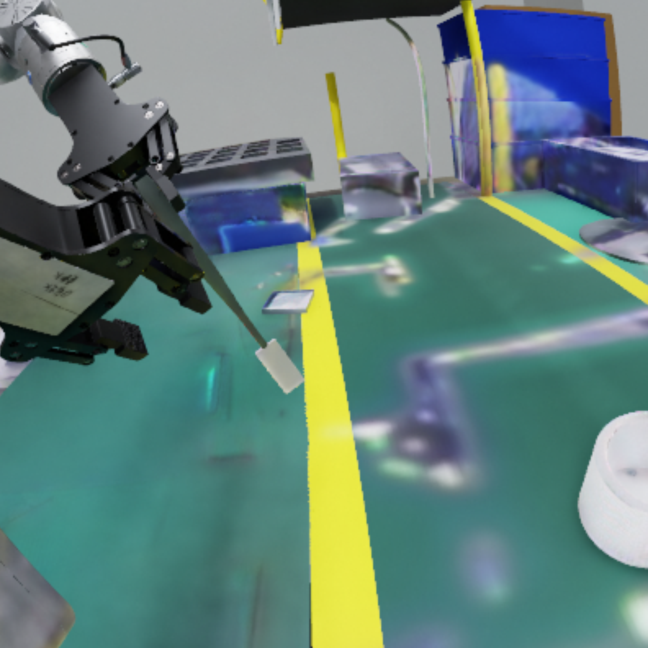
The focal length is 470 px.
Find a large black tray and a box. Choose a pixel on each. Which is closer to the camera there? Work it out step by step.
Large black tray: pixel (290, 162), depth ≈ 81.0 cm
Box: pixel (360, 177), depth ≈ 91.1 cm
Comparison: 81.0 < 91.1
Closer: large black tray
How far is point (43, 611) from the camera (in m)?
0.07
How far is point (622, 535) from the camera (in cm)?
18.3
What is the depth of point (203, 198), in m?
0.83
